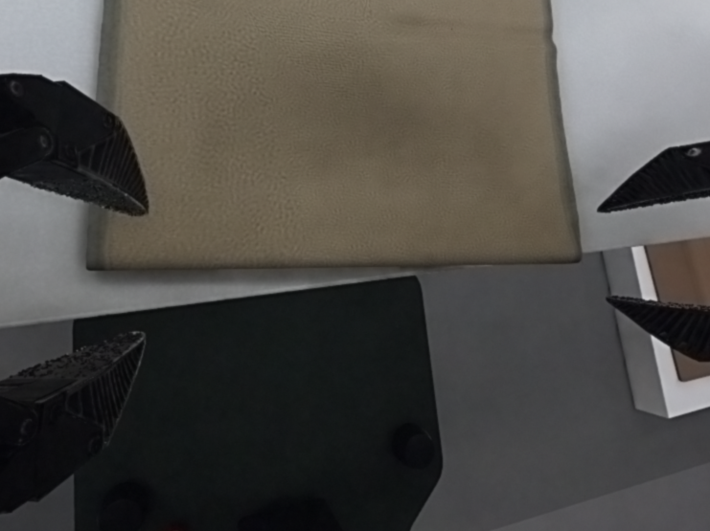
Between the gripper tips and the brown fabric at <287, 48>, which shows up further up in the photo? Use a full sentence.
The brown fabric at <287, 48> is further up in the photo.
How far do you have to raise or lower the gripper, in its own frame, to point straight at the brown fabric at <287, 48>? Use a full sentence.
For the arm to point straight at the brown fabric, its up/down shift in the gripper's own frame is 14.2 centimetres up.
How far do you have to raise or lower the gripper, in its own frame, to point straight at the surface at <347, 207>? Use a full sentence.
For the arm to point straight at the surface at <347, 207>, its up/down shift in the gripper's own frame is 4.0 centimetres up.
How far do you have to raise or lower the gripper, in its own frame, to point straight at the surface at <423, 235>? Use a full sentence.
For the arm to point straight at the surface at <423, 235>, its up/down shift in the gripper's own frame is 2.2 centimetres up.
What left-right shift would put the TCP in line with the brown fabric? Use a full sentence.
Relative to the jaws, the side-to-side position of the brown fabric is 6.4 centimetres right.
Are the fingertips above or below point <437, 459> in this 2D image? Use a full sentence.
The fingertips appear above point <437, 459> in the 2D image.
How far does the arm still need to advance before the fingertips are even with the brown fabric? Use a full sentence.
To be level with the brown fabric, the gripper must still advance 5.7 centimetres.
